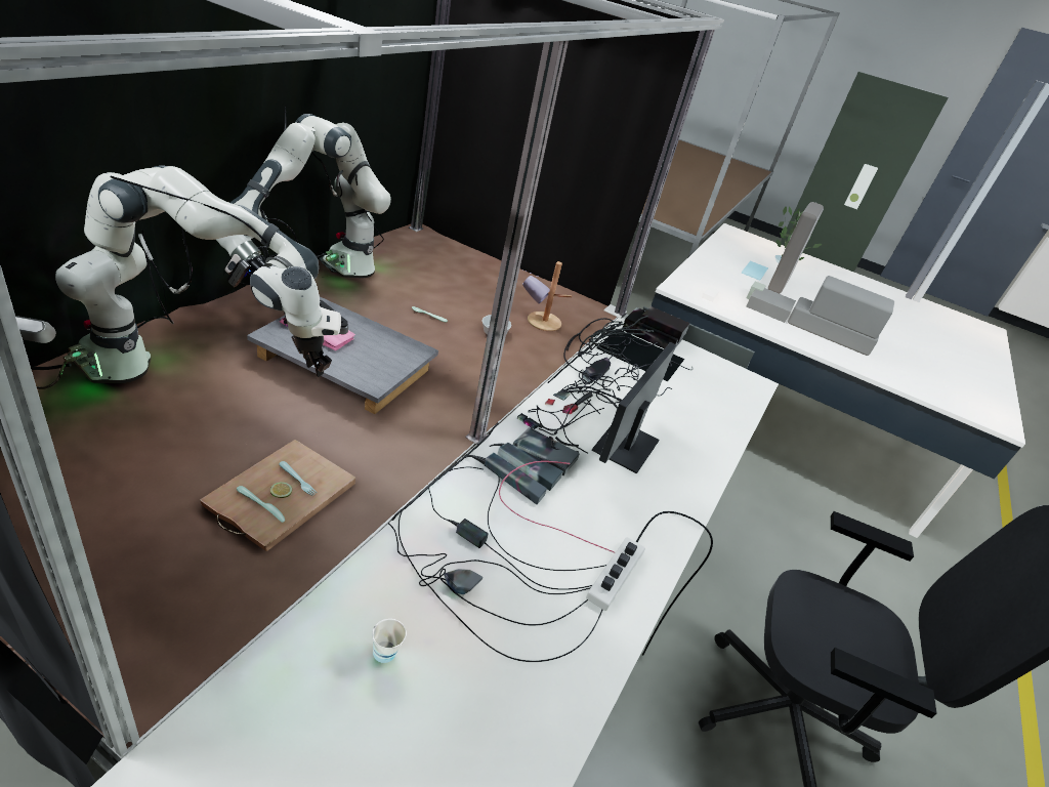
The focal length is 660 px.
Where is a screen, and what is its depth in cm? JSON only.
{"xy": [627, 420], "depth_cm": 205.3}
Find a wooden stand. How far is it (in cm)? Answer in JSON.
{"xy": [552, 322], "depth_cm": 283.1}
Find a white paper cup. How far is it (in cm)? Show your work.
Pixel: (382, 630)
Edge pixels: (389, 618), (389, 661)
Size in pixels = 661 - 618 = 43 px
Physical size ≈ 9.2 cm
Distance from the camera = focal length × physical size / size in pixels = 660 × 9.2 / 43 = 141.2 cm
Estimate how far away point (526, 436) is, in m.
2.161
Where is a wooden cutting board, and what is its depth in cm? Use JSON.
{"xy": [256, 523], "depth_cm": 168.7}
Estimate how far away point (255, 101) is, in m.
2.282
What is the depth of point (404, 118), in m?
2.941
